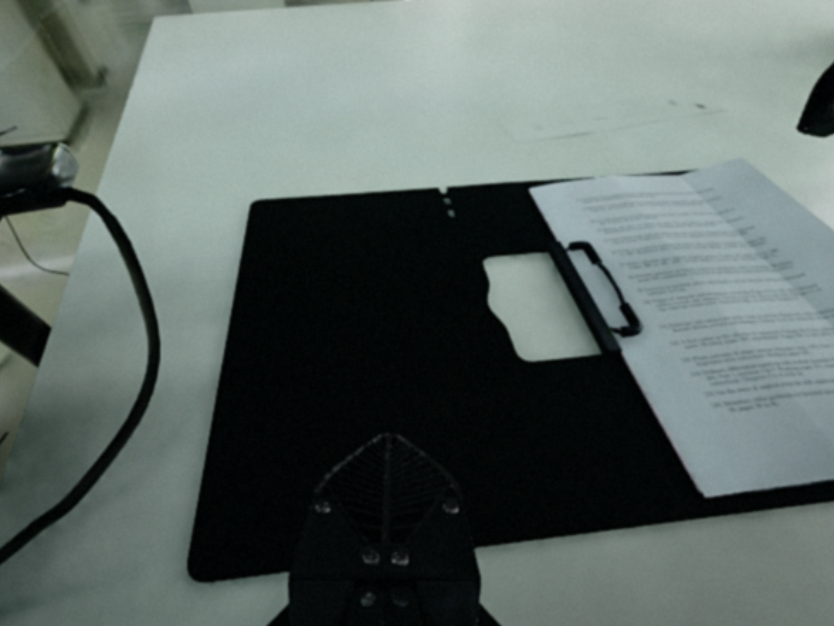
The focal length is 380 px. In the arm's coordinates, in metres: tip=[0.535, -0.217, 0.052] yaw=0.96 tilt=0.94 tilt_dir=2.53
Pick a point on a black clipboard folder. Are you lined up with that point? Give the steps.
Black clipboard folder: at (414, 347)
Where the gripper would land if it went straight down: (391, 494)
Error right in the picture ≈ 0.016 m
Error up in the picture ≈ 0.101 m
Picture right, in the arm's axes = (cos(yaw), sin(yaw)) = (cos(0.96), sin(0.96)) = (0.574, 0.819)
Picture up, in the arm's axes = (-sin(yaw), cos(yaw)) = (-0.819, 0.574)
Move = error right × picture right + error up × picture up = 0.016 × (0.574, 0.819) + 0.101 × (-0.819, 0.574) = (-0.074, 0.071) m
Goal = tip + move = (0.535, -0.217) + (-0.074, 0.071) = (0.461, -0.146) m
Length of the move = √((-0.074)² + 0.071²) = 0.103 m
Lined up (within 0.02 m)? 0.103 ≥ 0.02, so no
